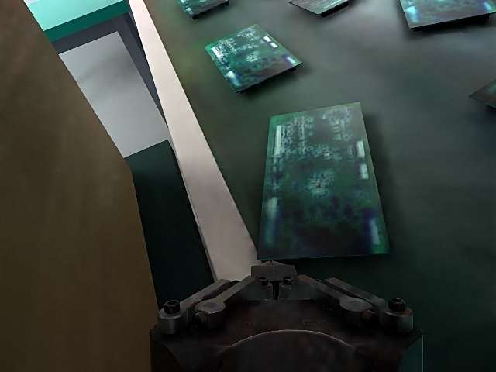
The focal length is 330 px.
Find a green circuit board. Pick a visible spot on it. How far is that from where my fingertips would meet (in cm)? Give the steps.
Where the fingertips would meet: at (269, 264), depth ~ 22.8 cm
Green circuit board: at (306, 207), depth ~ 27.9 cm
Forward = object depth - fingertip depth = 27.9 - 22.8 = 5.1 cm
Right of the fingertips ~ 3.5 cm
Down from the fingertips ~ -3.7 cm
Distance = sqrt(forward**2 + right**2 + down**2) = sqrt(5.1**2 + 3.5**2 + (-3.7)**2) = 7.2 cm
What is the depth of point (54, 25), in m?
1.026
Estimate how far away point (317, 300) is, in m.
0.132
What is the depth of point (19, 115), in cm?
20.2
